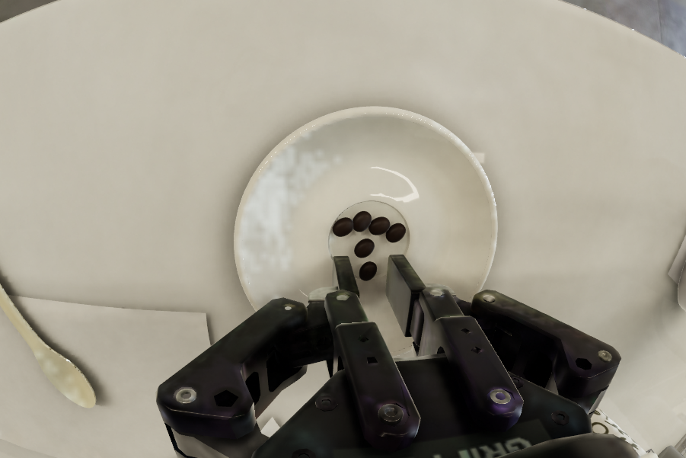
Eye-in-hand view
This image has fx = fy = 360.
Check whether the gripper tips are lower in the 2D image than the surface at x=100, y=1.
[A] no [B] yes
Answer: B
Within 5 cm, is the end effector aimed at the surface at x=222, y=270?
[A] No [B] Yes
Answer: A
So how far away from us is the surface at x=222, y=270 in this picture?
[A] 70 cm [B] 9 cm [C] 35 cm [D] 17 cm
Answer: D
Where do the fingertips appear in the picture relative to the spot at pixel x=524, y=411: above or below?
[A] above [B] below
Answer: A
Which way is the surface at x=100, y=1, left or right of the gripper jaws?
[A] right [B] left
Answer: B
